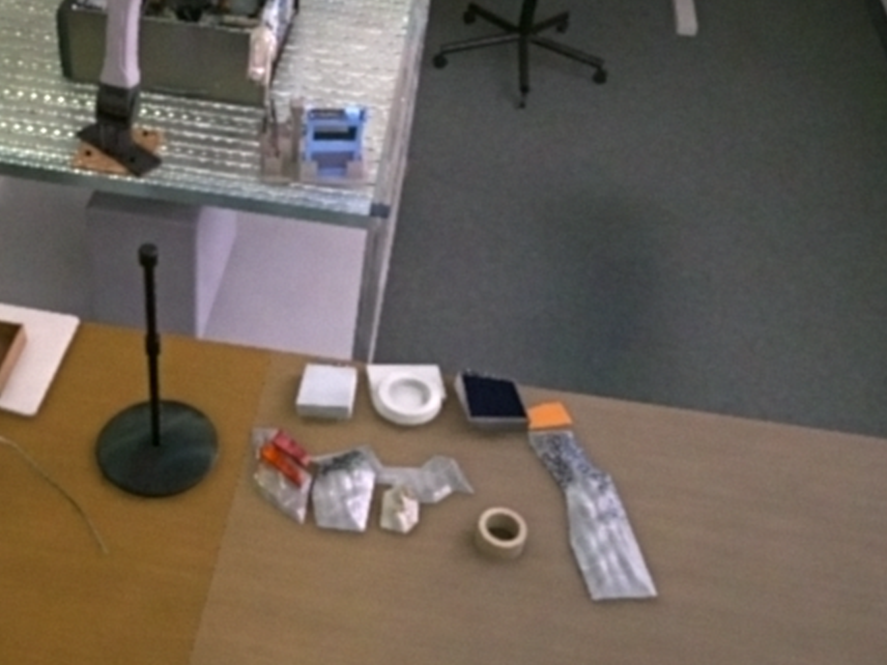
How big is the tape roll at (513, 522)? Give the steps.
True size ≈ 8.0 cm
Opposite edges: (500, 508), (500, 560)
Size in pixels = 560 − 508 = 52 px
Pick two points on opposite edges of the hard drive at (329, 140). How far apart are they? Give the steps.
True size ≈ 11.2 cm
Opposite edges: (305, 140), (361, 140)
Size in pixels = 361 − 305 = 56 px
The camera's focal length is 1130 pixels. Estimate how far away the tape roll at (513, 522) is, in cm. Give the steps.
Distance from the camera = focal length × true size ÷ size in pixels = 1130 × 8.0 ÷ 52 = 173.8 cm
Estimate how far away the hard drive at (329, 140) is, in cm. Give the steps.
Distance from the camera = focal length × true size ÷ size in pixels = 1130 × 11.2 ÷ 56 = 226.0 cm
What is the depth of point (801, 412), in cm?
300.8
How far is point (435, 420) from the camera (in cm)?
193.8
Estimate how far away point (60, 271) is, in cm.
307.2
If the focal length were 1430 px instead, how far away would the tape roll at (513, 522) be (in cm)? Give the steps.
Distance from the camera = focal length × true size ÷ size in pixels = 1430 × 8.0 ÷ 52 = 220.0 cm
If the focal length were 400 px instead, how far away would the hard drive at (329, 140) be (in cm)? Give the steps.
Distance from the camera = focal length × true size ÷ size in pixels = 400 × 11.2 ÷ 56 = 80.0 cm
